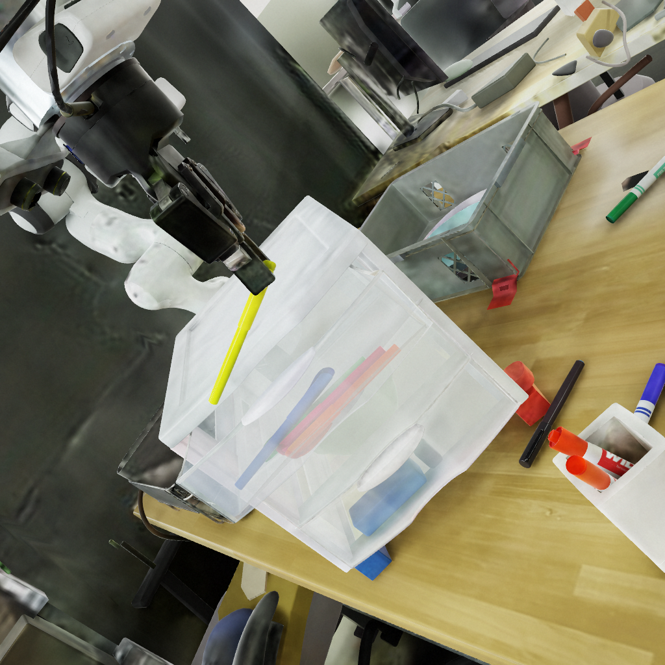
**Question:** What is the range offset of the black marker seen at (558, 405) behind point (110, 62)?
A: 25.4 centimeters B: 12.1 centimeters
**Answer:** A

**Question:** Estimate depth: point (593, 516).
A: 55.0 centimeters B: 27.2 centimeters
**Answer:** A

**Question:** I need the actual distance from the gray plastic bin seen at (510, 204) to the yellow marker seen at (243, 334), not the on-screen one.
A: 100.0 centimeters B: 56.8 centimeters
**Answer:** B

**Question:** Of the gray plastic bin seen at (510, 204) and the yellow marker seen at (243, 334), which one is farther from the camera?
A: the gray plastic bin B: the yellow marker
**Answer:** A

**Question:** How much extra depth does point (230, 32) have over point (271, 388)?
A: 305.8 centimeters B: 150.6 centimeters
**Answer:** B

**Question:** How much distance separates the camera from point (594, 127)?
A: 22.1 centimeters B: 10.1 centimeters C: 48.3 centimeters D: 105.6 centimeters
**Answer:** D

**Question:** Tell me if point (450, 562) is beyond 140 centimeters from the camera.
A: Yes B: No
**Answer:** B

